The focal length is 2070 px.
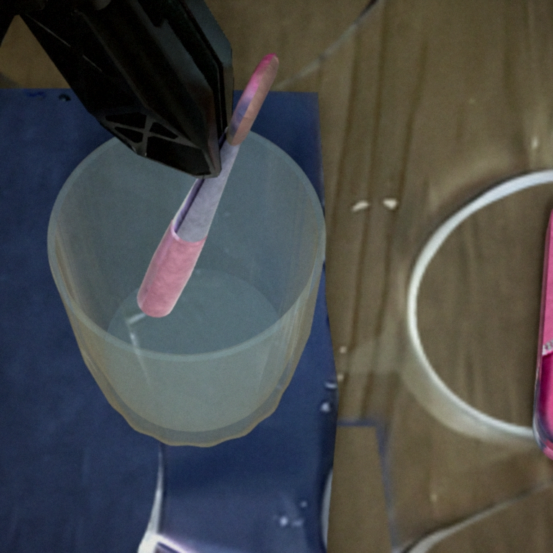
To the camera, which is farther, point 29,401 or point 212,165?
point 29,401

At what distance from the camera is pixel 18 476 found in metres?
0.585

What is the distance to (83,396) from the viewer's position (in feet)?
1.959

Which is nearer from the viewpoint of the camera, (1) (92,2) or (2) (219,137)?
(1) (92,2)

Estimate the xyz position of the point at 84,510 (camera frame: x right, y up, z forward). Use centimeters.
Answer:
(-5.4, -6.6, 58.1)

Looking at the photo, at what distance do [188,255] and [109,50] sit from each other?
0.095 m

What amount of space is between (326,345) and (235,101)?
0.089 m

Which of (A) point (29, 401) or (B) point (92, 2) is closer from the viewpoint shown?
(B) point (92, 2)

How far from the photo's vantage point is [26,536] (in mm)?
577

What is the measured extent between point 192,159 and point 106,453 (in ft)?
0.406

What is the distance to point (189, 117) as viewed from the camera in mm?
477

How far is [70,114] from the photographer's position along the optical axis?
0.642 meters

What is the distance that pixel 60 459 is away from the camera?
58.8cm

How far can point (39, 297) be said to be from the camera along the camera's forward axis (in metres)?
0.612

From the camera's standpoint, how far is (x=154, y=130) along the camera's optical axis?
1.574 feet

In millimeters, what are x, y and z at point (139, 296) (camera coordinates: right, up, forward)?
(-37, -5, 563)

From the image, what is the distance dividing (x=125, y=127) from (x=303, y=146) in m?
0.165
